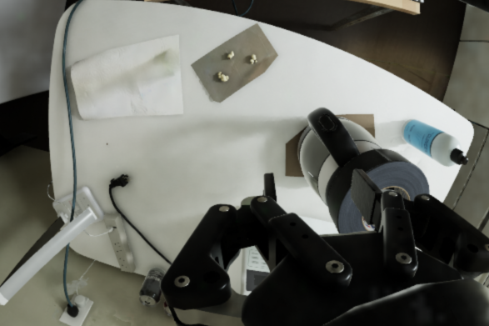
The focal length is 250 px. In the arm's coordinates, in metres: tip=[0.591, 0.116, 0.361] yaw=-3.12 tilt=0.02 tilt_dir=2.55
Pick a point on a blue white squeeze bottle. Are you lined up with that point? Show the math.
Blue white squeeze bottle: pixel (434, 145)
Where the gripper would land: (273, 102)
Gap right in the image ≈ 0.315 m
Gap up in the image ≈ -0.053 m
Image right, in the arm's axes = (cos(yaw), sin(yaw)) = (cos(-3.12), sin(-3.12)) = (-1.000, -0.022)
Image up, in the arm's axes = (-sin(yaw), cos(yaw)) = (0.022, -1.000)
Move = gap right × image right + gap up × image up = 0.315 × (-1.000, -0.022) + (-0.053) × (0.022, -1.000) = (-0.316, 0.046) m
Goal = tip + move = (0.591, 0.116) + (-0.316, 0.046) = (0.275, 0.162) m
Distance to move = √((-0.316)² + 0.046²) = 0.319 m
Lined up (within 0.02 m)? 0.319 ≥ 0.02, so no
